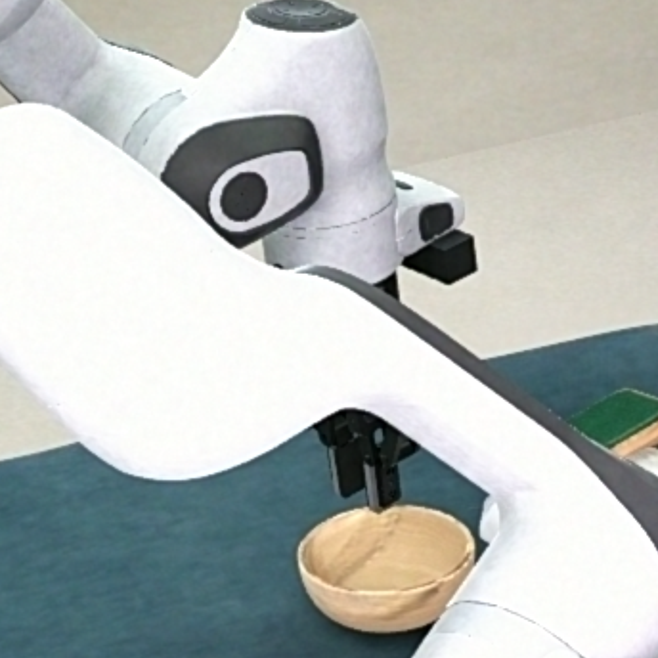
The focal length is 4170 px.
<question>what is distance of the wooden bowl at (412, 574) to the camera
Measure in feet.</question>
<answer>9.1 ft</answer>
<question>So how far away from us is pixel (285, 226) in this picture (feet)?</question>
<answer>8.5 ft</answer>
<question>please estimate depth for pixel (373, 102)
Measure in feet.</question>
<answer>8.4 ft</answer>
